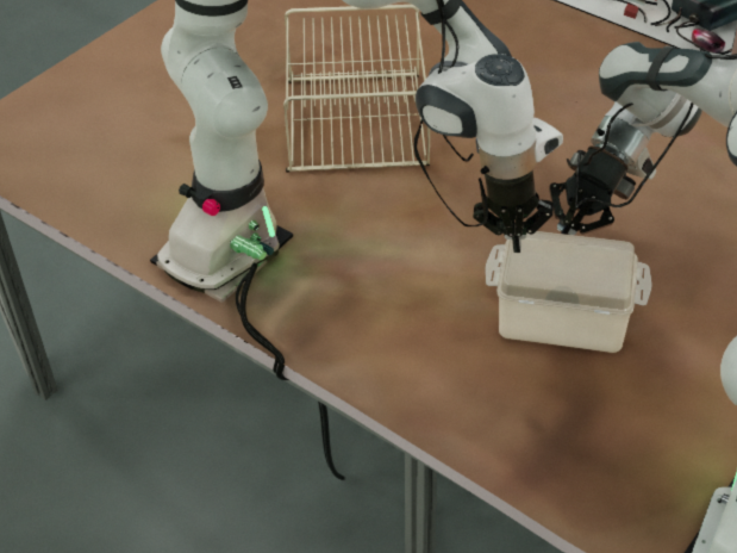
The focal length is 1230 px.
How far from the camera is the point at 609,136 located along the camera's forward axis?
2052 millimetres

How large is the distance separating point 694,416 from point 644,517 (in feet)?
0.702

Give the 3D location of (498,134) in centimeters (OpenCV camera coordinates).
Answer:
(18.9, -20.7, 178.2)

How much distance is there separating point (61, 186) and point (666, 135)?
3.694ft

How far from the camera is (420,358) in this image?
2023 millimetres

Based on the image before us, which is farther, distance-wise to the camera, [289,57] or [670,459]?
[289,57]

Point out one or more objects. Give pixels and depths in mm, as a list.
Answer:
- white storage box (549, 266): 1977 mm
- white wire rack (331, 167): 2354 mm

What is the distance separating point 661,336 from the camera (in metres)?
2.042

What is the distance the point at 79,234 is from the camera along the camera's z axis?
2.252 meters

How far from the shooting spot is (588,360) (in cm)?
201.0

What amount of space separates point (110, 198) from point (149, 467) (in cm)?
72.7

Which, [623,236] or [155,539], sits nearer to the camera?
[623,236]

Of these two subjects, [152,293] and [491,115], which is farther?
[152,293]

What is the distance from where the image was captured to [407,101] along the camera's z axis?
247.1 cm

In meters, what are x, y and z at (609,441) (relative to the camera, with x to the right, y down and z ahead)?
(0.372, 0.255, 1.894)

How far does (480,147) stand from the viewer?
1.833 metres

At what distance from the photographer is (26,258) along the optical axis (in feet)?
10.646

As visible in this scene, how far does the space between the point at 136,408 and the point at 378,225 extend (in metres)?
0.937
